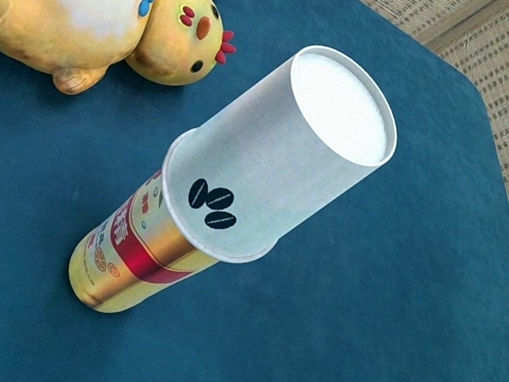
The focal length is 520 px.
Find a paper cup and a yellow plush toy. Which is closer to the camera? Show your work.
Paper cup: pixel (247, 164), depth ≈ 19.8 cm
Yellow plush toy: pixel (98, 19), depth ≈ 34.8 cm
Depths: 19.8 < 34.8
Answer: paper cup
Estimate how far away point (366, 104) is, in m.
0.208
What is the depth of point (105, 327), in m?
0.355
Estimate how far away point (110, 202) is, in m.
0.398
